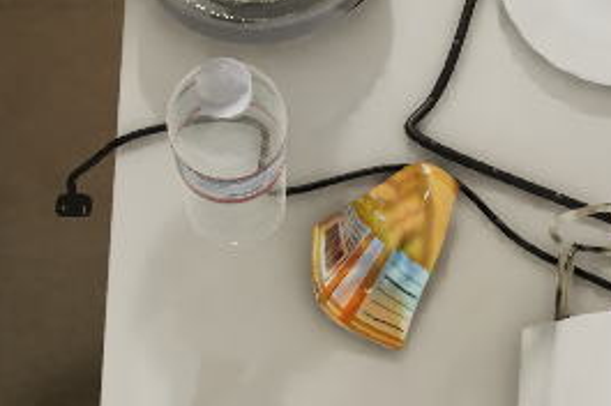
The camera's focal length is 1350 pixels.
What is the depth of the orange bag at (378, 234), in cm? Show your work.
Actual size ≈ 11.0 cm
Edges: (342, 324), (406, 166)
Size in pixels = √((406 - 342)² + (324 - 166)²) = 170 px
Depth = focal length × actual size / size in pixels = 1350 × 11.0 / 170 = 87.4 cm
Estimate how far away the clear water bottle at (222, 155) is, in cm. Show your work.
Actual size ≈ 6.1 cm
Edges: (172, 155), (285, 155)
Size in pixels = 285 - 172 = 113 px
Depth = focal length × actual size / size in pixels = 1350 × 6.1 / 113 = 72.9 cm
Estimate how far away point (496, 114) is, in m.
0.919
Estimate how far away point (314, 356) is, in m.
0.844
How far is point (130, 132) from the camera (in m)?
0.871
